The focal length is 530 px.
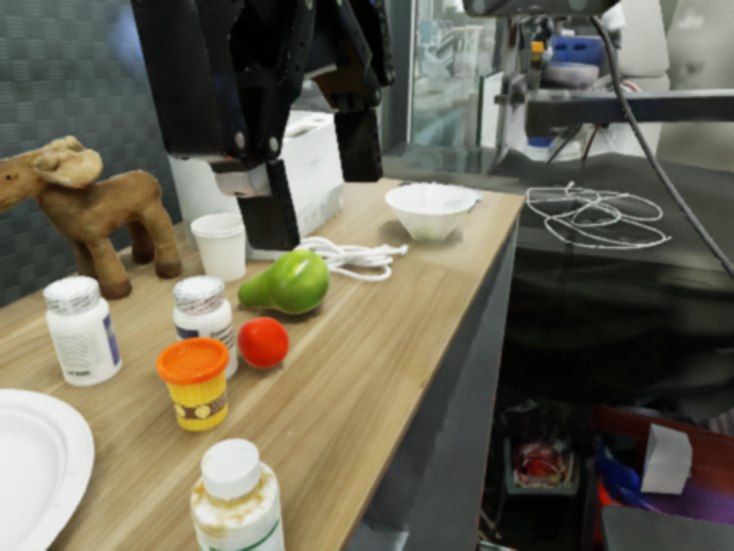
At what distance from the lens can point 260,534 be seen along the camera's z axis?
0.814 feet

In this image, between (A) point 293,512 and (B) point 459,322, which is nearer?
(A) point 293,512

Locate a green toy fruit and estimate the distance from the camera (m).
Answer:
(293,286), 0.513 m

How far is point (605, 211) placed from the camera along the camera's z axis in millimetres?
1103

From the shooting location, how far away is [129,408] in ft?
1.374

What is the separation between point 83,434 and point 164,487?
0.228 ft

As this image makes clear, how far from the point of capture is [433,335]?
0.515 m

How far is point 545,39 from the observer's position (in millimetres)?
442

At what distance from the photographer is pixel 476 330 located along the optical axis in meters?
0.982

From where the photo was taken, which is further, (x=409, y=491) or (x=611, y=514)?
(x=409, y=491)

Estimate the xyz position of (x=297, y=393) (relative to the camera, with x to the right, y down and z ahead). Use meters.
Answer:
(-0.057, 0.098, 0.435)

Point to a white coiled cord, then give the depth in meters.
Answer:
(336, 258), 0.637 meters

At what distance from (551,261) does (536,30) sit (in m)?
0.592

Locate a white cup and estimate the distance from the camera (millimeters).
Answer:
(220, 228), 632 millimeters

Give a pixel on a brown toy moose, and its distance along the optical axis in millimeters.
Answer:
(125, 201), 561 millimeters

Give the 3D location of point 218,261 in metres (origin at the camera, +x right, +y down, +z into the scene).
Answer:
(-0.168, -0.015, 0.595)

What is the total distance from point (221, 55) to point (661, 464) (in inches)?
51.72

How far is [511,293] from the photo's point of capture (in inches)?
40.79

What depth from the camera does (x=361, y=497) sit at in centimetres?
34.3

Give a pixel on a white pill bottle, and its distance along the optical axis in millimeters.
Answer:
[92, 363], 435 millimeters

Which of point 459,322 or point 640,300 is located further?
point 640,300

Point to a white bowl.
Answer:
[416, 203]

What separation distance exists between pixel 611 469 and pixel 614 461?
0.108 ft
